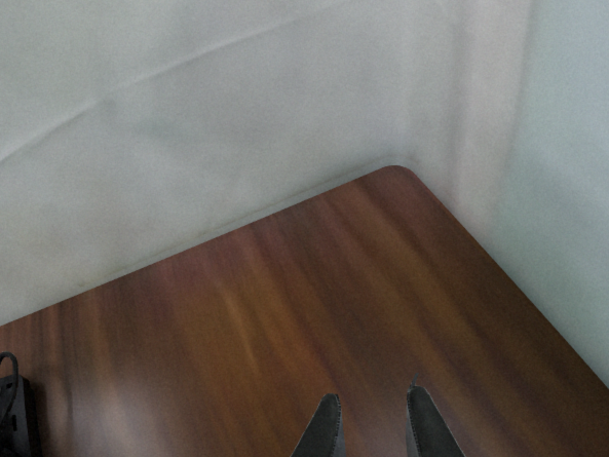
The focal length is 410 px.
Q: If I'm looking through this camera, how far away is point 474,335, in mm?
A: about 278 millimeters
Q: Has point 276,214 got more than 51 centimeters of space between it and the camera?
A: no
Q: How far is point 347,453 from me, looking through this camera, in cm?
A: about 24.7 centimeters
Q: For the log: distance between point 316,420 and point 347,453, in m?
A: about 0.198 meters
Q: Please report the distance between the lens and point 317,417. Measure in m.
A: about 0.084 meters
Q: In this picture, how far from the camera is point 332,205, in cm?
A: about 37.3 centimeters
